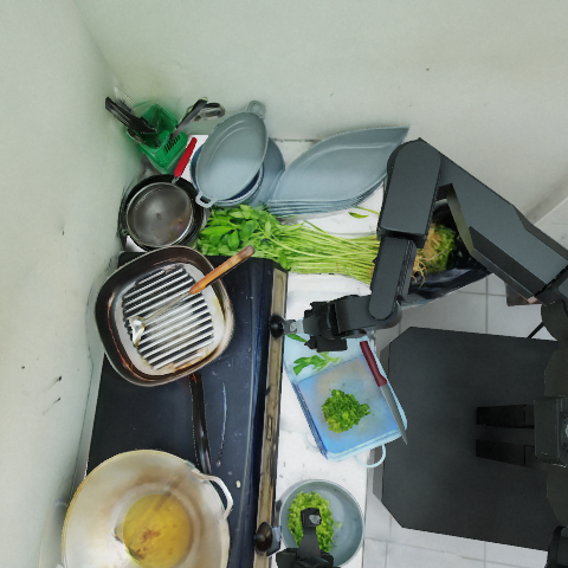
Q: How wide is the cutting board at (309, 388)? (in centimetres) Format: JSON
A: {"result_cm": 15.8}
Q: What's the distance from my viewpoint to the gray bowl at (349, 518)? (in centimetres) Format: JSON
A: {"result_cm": 104.0}
